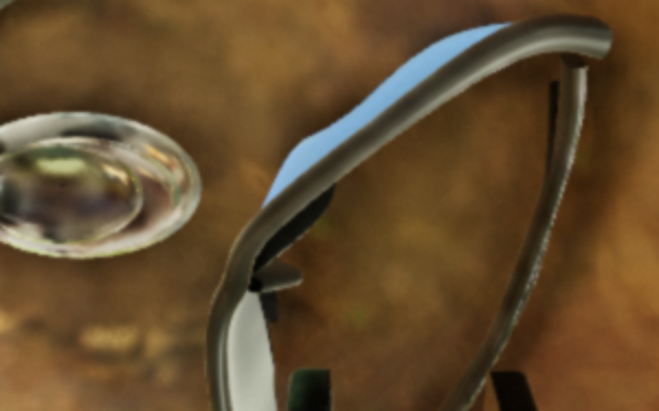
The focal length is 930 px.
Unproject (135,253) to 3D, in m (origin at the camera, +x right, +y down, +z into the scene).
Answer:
(-0.046, 0.011, 0.221)

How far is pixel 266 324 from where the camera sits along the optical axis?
216 mm

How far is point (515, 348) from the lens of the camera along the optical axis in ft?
0.669

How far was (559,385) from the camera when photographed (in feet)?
0.657

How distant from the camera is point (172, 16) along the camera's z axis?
0.649 feet

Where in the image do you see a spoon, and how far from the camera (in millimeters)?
(97, 170), 204 millimeters

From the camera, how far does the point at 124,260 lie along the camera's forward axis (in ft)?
0.729

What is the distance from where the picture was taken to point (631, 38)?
0.545ft

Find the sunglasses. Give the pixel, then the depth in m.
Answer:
(238, 300), 0.175 m

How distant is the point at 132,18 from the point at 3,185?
45 millimetres

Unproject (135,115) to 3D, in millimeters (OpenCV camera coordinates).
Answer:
(-44, -20, 209)

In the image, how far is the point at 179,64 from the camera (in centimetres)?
20.3

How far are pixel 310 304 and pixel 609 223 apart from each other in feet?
0.245

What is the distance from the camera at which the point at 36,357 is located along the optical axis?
21.8 centimetres
